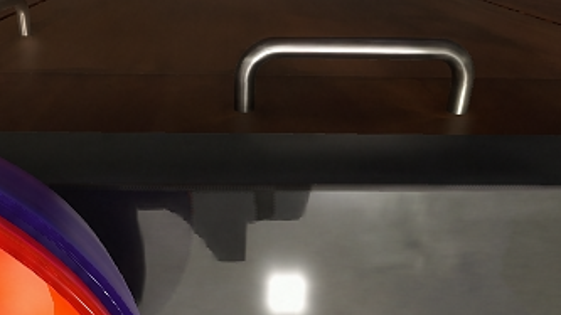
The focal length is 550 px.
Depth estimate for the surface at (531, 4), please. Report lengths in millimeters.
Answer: 671 mm or so.
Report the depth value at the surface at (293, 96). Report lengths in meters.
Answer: Somewhere near 0.266 m.
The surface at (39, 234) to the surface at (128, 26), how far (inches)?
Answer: Best guess: 15.7 in.
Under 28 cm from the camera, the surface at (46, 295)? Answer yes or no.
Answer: yes
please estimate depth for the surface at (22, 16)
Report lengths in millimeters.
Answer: The depth is 407 mm.
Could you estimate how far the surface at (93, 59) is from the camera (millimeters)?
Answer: Looks like 350 mm.
